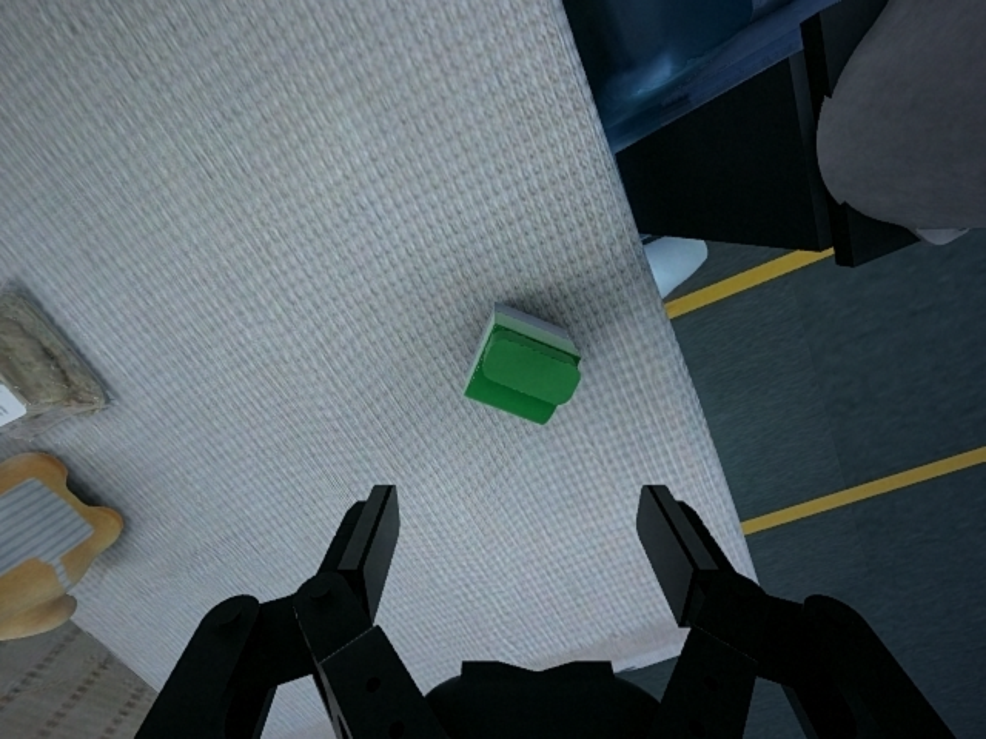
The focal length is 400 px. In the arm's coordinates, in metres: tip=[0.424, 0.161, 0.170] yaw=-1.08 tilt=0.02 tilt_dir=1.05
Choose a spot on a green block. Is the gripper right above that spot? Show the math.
Green block: at (549, 377)
Where the gripper would land: (509, 380)
Gap right in the image ~ 0.024 m
Gap up in the image ~ 0.002 m
Image right, in the arm's axes = (cos(yaw), sin(yaw)) = (cos(-1.08), sin(-1.08)) = (0.471, -0.882)
Image up, in the arm's axes = (-sin(yaw), cos(yaw)) = (0.882, 0.471)
Move = gap right * image right + gap up * image up = 0.024 * (0.471, -0.882) + 0.002 * (0.882, 0.471) = (0.013, -0.020) m
Target = tip + move = (0.424, 0.161) + (0.013, -0.020) = (0.437, 0.141) m
Distance to move = sqrt(0.013**2 + (-0.020)**2) = 0.024 m
Lined up (within 0.02 m)? 0.024 >= 0.02, so no
